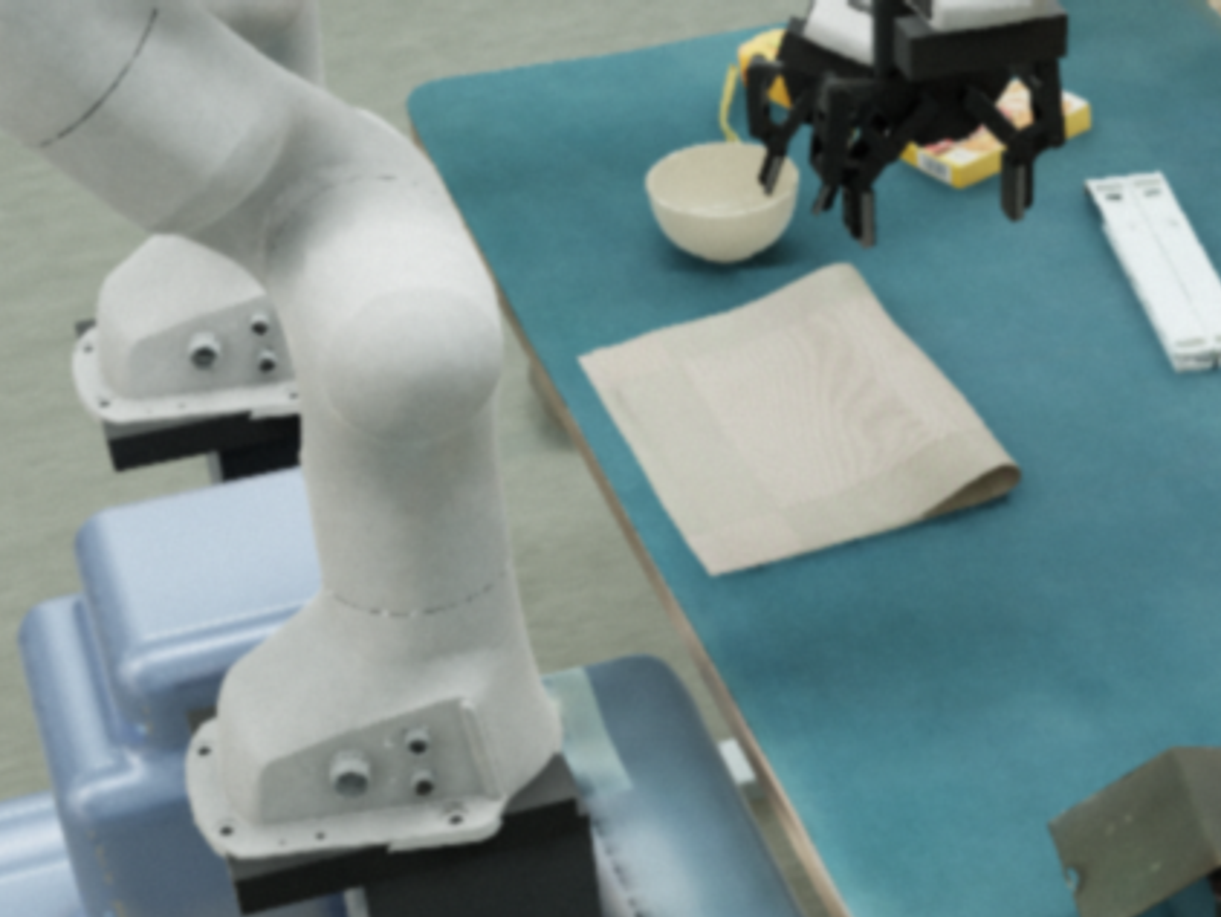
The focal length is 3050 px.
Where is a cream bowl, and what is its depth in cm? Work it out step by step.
Location: (733, 218)
Edge pixels: (651, 201), (794, 201)
Span in pixels = 794 − 651 = 143 px
Real span ≈ 10.9 cm
Distance = focal length × real span / span in pixels = 3050 × 10.9 / 143 = 232.5 cm
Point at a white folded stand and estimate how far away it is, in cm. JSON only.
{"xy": [1179, 287], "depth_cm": 229.2}
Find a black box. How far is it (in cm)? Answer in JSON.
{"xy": [1210, 860], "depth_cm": 164.4}
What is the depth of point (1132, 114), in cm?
255.3
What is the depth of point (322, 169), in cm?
162.6
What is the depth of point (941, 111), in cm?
172.1
